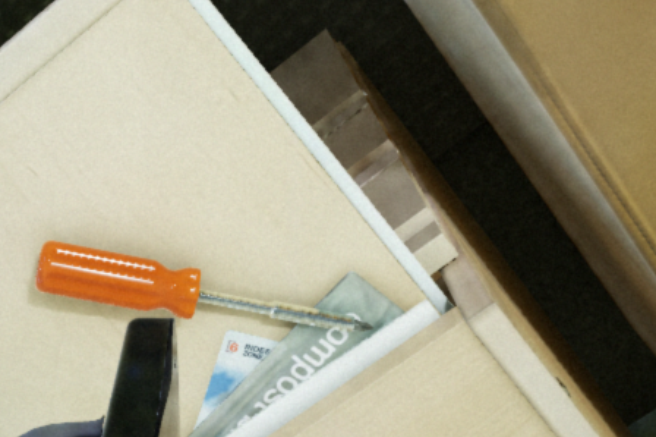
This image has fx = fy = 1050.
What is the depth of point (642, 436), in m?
1.457
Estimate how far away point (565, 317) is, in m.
1.420
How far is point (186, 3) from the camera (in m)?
0.520
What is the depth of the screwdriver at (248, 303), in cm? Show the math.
Actual size ≈ 18.7 cm
Endpoints: (38, 264), (371, 326)
Size in pixels = sqrt((371 - 38)^2 + (326 - 264)^2) = 339 px
Depth = focal length * actual size / size in pixels = 1050 * 18.7 / 339 = 57.9 cm
